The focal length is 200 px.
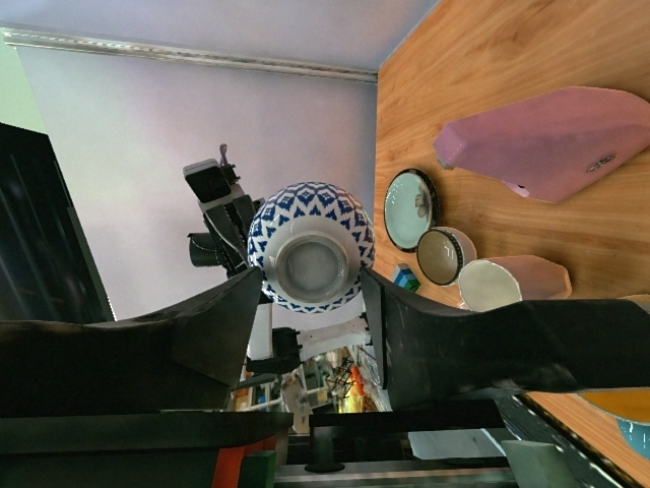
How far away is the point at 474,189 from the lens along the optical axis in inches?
15.20

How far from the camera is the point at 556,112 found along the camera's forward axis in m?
0.204

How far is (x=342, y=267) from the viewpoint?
13.6cm

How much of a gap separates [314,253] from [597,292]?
0.365m

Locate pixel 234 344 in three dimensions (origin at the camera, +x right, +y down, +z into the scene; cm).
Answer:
(-4.5, 5.0, 10.1)

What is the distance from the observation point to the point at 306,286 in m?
0.141

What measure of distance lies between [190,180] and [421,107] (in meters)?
0.535

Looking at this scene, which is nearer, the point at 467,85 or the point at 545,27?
the point at 545,27

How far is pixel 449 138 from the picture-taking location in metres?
0.203

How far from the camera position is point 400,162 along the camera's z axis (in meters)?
0.591

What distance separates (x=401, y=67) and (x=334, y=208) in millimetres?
640

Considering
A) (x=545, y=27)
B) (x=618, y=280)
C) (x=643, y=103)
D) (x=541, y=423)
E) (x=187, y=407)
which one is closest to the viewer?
(x=187, y=407)

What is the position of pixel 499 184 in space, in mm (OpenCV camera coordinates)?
(296, -101, 345)

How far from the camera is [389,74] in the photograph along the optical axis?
60.3 cm

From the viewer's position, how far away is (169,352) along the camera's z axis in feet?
0.192

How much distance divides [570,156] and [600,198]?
91 millimetres

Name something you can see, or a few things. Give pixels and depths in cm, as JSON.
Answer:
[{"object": "pink metronome", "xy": [557, 130], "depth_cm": 19.1}, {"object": "black-rimmed plate", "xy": [429, 184], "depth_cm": 46.4}, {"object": "white bowl", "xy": [457, 234], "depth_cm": 36.7}]

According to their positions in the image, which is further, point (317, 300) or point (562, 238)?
point (562, 238)
